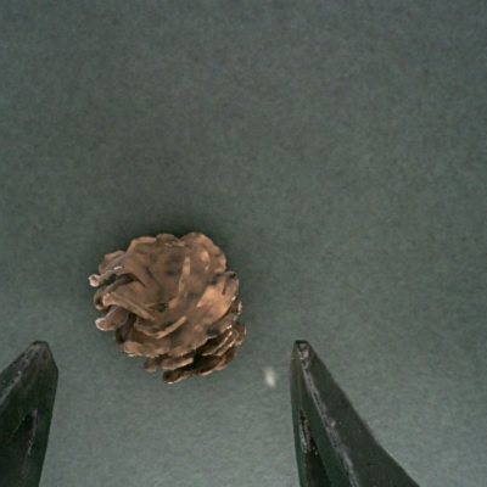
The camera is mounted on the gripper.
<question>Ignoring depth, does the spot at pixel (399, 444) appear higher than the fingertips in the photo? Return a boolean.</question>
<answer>False.</answer>
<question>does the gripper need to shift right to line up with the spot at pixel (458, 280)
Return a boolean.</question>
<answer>True</answer>
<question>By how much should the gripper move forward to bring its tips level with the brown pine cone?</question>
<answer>Something like 1.4 centimetres.</answer>
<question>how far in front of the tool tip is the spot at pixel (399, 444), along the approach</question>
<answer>0.6 centimetres or so.</answer>
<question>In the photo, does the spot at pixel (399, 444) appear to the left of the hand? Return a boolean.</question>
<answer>False</answer>
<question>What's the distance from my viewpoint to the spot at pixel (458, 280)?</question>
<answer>About 15.0 centimetres from the camera.</answer>
